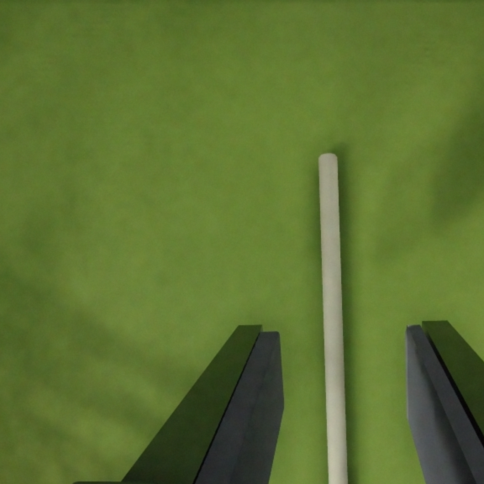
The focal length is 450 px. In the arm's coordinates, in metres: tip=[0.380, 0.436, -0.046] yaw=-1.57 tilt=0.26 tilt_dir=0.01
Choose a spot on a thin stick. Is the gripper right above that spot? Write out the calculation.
Thin stick: at (332, 355)
Spot straight below the gripper: (341, 345)
Error right in the picture ≈ -0.003 m
Error up in the picture ≈ -0.002 m
Picture right, in the arm's axes = (cos(yaw), sin(yaw)) = (cos(-1.57), sin(-1.57)) = (0.001, -1.000)
Picture up, in the arm's axes = (-sin(yaw), cos(yaw)) = (1.000, 0.001)
Move = error right × picture right + error up × picture up = -0.003 × (0.001, -1.000) + (-0.002) × (1.000, 0.001) = (-0.002, 0.003) m
Target = tip + move = (0.380, 0.436) + (-0.002, 0.003) = (0.378, 0.439) m
Distance to move = √((-0.002)² + 0.003²) = 0.004 m
Lined up (within 0.02 m)? 0.004 < 0.02, so yes
